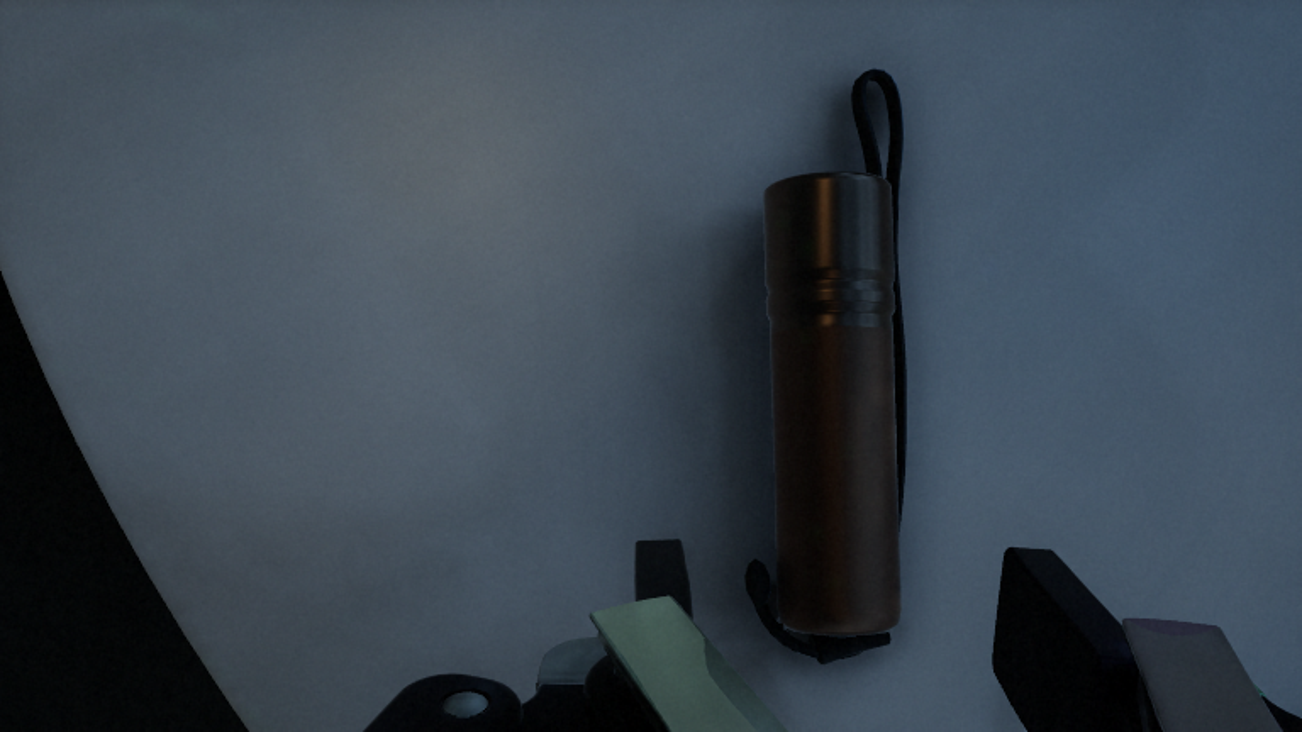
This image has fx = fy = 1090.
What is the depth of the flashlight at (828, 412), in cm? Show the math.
Actual span ~ 10.1 cm
Opposite edges: (820, 664), (836, 171)
Span in pixels = sqrt((836 - 820)**2 + (664 - 171)**2) = 493 px
Depth = focal length * actual span / span in pixels = 1090 * 10.1 / 493 = 22.3 cm
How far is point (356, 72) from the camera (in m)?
0.247
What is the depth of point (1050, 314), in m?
0.239
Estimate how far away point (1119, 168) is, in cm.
24.2
